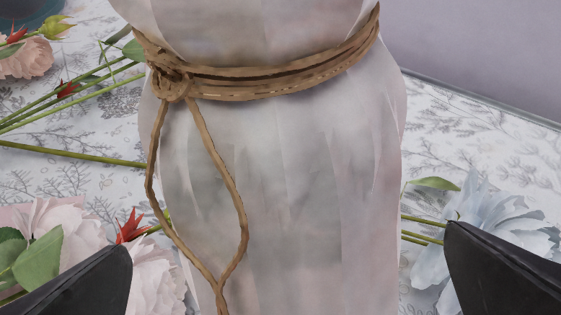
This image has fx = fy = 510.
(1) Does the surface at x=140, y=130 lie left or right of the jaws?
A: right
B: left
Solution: B
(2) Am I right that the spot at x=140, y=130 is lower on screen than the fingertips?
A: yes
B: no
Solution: B
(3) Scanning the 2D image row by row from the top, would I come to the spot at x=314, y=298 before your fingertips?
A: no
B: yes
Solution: A
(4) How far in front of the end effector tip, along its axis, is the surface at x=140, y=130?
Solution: 17 mm.
